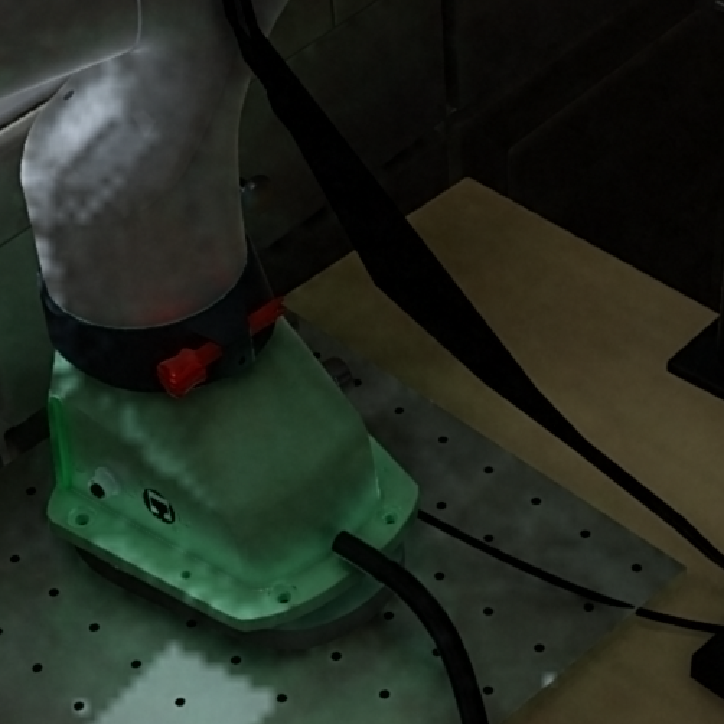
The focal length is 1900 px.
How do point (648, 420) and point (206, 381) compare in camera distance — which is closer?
point (206, 381)

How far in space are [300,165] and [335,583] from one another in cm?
39.7

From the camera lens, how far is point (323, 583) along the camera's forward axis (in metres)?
1.020

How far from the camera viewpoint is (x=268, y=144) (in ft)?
4.221

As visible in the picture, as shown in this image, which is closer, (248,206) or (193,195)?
(193,195)

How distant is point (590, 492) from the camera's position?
1129mm

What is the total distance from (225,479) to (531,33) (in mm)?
600

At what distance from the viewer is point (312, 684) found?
1.018m

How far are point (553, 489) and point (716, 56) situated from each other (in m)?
0.708

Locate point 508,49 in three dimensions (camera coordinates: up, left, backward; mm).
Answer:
(236, -110, -1452)

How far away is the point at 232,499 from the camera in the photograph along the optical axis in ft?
3.260

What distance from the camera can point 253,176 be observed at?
126.0 centimetres

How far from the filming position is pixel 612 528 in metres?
1.089

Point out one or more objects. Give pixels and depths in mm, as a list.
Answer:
- black cord [414, 599]: 992 mm

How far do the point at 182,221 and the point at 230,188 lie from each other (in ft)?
0.119

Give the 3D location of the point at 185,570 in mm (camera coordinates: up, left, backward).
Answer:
(-114, 97, -1033)

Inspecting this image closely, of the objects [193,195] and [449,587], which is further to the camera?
[449,587]

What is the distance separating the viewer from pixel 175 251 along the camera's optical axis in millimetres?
959
